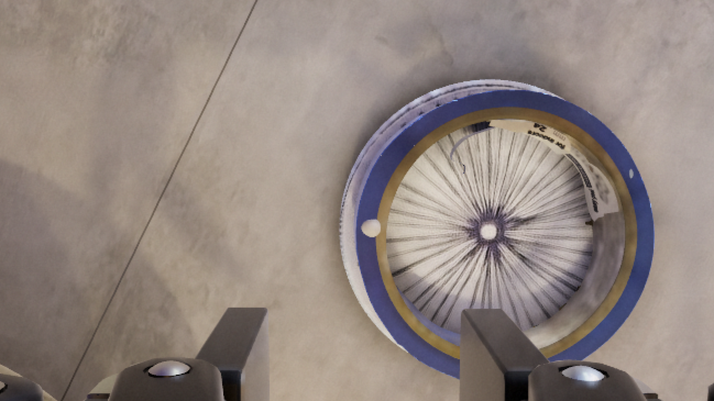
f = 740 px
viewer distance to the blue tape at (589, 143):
232 mm
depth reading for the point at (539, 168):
257 mm
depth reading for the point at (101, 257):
262 mm
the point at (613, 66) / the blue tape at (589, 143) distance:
47 mm
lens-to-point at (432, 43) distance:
261 mm
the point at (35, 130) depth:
258 mm
